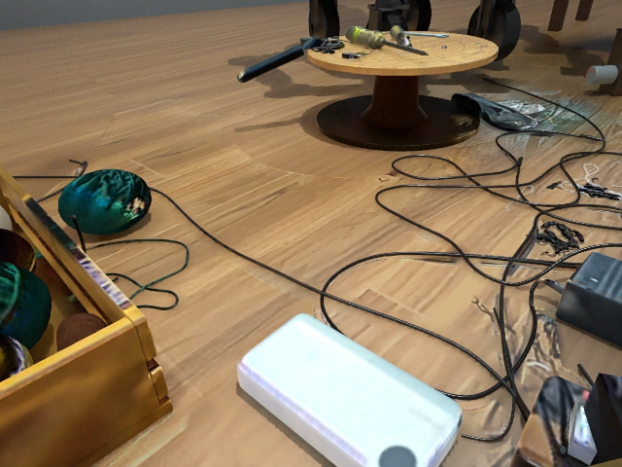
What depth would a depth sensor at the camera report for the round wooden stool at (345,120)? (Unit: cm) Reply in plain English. Estimated at 95.5 centimetres.
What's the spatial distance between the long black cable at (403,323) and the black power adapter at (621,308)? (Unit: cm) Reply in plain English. Roughly 18.8 centimetres in a straight line.
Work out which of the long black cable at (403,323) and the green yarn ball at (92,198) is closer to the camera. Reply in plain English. Pretty sure it's the long black cable.
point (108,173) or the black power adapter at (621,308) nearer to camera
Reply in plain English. The black power adapter at (621,308), it seems.
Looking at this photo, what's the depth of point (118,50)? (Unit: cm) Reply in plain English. Looks like 182.2 centimetres.
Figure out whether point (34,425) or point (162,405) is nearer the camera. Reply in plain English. Should be point (34,425).
